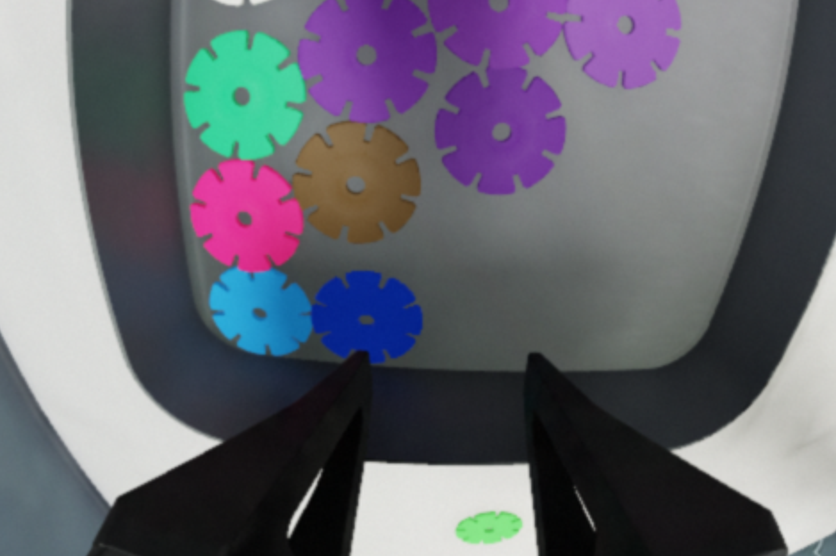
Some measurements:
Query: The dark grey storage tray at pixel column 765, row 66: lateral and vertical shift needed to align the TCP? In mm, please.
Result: right 91 and up 79
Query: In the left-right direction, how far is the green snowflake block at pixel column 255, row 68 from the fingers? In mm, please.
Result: left 47
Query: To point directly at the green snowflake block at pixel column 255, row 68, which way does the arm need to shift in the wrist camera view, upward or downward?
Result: up
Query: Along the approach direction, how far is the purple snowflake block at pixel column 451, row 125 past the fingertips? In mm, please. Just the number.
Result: 21
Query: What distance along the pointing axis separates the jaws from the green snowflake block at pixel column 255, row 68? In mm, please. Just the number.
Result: 17
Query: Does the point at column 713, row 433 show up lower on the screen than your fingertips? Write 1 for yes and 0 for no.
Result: 1
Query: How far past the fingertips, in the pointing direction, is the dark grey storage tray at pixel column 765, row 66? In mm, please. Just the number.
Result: 30
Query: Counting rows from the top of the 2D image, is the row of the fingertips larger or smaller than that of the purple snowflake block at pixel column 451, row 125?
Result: larger
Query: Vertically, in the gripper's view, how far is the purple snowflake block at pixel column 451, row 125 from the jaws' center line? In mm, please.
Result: up 58
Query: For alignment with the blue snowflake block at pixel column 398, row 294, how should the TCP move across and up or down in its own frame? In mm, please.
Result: left 14 and up 11
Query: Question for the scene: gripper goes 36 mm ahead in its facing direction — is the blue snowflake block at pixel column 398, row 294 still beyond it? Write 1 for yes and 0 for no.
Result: 0
